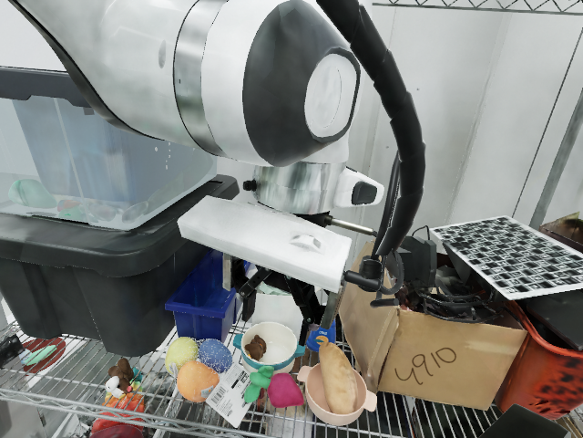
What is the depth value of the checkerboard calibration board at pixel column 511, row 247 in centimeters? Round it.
It's about 63 cm away.
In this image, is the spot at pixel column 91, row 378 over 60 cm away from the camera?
yes
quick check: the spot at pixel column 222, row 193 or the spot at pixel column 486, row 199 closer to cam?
That's the spot at pixel column 222, row 193.
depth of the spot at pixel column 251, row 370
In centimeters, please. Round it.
Estimated at 63 cm.
